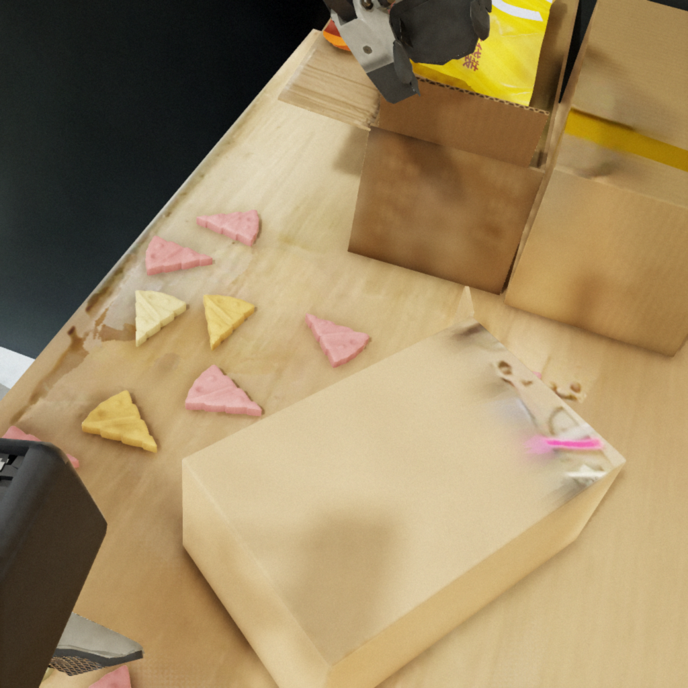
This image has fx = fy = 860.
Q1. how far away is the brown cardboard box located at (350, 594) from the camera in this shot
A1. About 39.7 centimeters from the camera.

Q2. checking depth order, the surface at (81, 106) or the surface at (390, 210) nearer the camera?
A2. The surface at (390, 210) is closest.

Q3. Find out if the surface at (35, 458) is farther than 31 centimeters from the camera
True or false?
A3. false

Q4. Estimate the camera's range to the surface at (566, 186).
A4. Looks like 58.7 centimeters.

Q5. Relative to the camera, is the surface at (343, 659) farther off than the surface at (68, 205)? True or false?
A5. false

